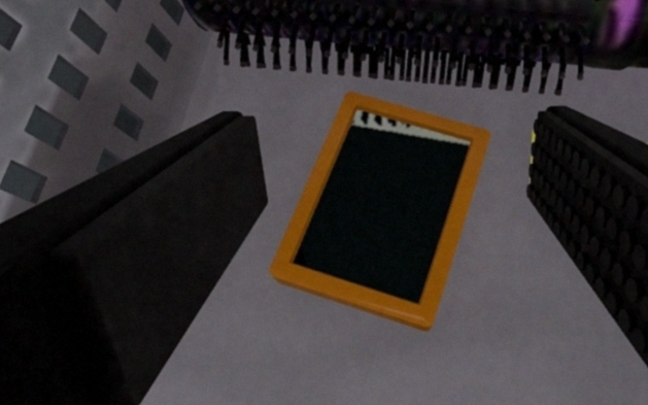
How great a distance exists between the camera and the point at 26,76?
0.335 ft

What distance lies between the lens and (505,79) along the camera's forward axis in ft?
0.435

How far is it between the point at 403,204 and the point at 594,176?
0.054m

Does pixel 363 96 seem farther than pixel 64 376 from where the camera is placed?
Yes

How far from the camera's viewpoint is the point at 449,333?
0.107m

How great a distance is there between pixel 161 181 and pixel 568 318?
9.3cm

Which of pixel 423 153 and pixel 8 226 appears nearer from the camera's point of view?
pixel 8 226

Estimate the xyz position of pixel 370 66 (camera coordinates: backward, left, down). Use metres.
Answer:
(-0.136, -0.014, -0.038)

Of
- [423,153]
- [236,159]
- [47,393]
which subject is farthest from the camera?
[423,153]

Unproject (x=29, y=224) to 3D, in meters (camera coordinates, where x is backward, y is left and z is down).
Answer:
(-0.054, 0.029, 0.002)

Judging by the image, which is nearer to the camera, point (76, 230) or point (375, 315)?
point (76, 230)

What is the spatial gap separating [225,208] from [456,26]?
0.236ft

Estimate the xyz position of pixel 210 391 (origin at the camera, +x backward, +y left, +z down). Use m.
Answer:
(-0.112, 0.025, 0.044)

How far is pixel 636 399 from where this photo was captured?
0.094 metres

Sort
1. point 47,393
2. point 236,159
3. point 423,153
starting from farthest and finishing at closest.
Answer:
point 423,153 → point 236,159 → point 47,393

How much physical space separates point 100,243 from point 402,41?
9.1 centimetres

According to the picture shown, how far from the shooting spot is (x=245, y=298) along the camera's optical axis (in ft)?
0.391

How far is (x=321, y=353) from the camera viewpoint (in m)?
0.111

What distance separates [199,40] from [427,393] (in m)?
0.115

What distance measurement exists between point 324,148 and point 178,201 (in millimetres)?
59

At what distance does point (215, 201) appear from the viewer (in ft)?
0.268

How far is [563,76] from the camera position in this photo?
0.109 m

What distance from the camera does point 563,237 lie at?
78 millimetres
